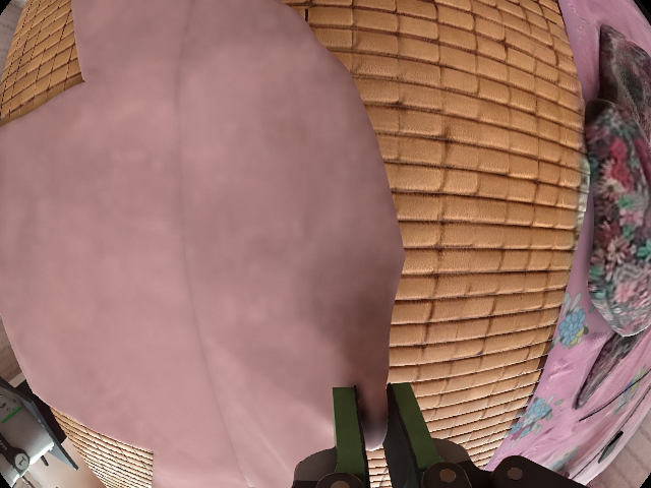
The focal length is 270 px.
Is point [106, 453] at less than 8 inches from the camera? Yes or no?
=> no
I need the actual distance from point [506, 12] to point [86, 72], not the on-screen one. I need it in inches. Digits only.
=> 15.8
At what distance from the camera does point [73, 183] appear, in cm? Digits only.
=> 16.9
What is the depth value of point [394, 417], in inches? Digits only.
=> 3.0
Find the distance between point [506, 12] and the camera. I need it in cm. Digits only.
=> 15.9
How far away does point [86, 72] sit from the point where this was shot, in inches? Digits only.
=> 5.7
